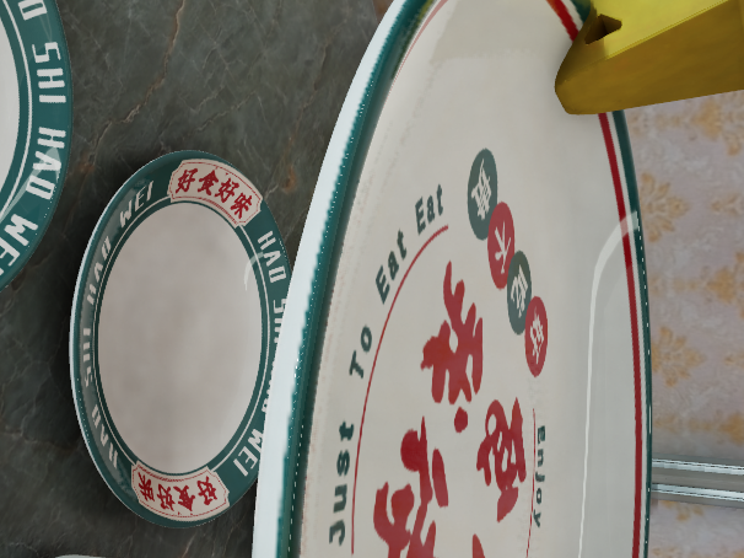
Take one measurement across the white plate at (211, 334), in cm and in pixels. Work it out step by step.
Actual size ≈ 17.5 cm
Edge pixels: (143, 518), (205, 152)
Apparent size = √((205 - 143)² + (518 - 152)²) = 371 px
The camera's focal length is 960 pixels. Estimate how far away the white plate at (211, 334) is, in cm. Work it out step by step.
Distance = focal length · actual size / apparent size = 960 · 17.5 / 371 = 45.3 cm
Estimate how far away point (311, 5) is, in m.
0.61
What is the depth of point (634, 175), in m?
0.22
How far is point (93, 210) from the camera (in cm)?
43.7
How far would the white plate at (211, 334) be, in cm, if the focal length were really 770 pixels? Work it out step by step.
Distance = focal length · actual size / apparent size = 770 · 17.5 / 371 = 36.3 cm
